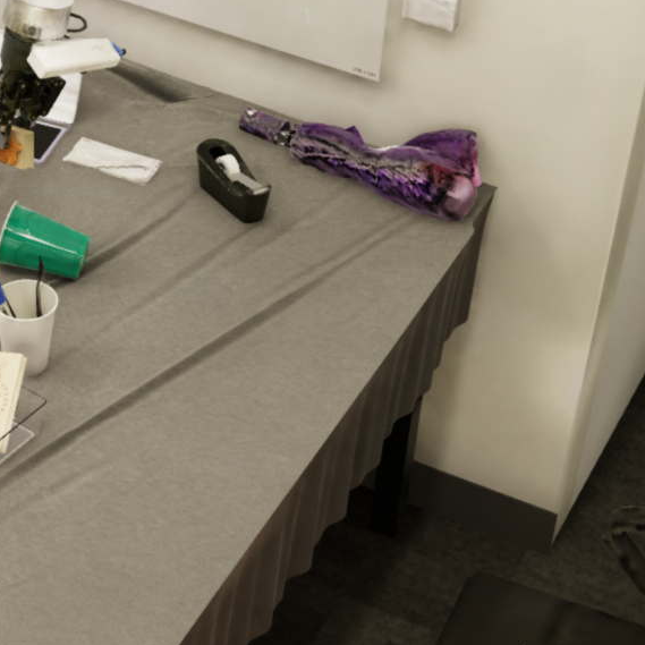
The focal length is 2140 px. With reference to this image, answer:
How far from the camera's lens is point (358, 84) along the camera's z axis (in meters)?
3.403

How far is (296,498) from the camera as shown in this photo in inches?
114.01

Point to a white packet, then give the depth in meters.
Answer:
[138,175], 3.332 meters

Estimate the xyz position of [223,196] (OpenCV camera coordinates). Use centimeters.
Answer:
(-15.2, -19.3, 328.6)

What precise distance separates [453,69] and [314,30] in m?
0.230

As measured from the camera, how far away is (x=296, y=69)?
3.440 meters

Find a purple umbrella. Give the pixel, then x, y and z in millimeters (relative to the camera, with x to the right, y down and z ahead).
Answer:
(439, 171), at (179, -232, 3288)

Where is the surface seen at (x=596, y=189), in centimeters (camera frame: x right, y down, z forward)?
(42.6, -20.6, 332.1)

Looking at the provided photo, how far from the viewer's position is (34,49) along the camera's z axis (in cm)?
280.8

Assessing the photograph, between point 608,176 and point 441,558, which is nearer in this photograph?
point 608,176

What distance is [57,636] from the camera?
2600 mm

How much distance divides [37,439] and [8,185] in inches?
22.69

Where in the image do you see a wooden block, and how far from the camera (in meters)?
(16,147), 2.946 meters

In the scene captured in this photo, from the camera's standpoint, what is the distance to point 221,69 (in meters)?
3.505

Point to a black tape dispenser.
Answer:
(248, 193)

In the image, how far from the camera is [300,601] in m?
3.672

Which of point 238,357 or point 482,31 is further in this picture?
point 482,31

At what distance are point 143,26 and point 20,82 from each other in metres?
0.654

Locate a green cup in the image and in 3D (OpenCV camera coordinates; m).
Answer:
(66,247), at (-0.371, -0.108, 3.098)

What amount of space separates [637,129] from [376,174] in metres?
0.407

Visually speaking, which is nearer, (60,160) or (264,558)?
(264,558)

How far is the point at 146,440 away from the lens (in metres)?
2.884
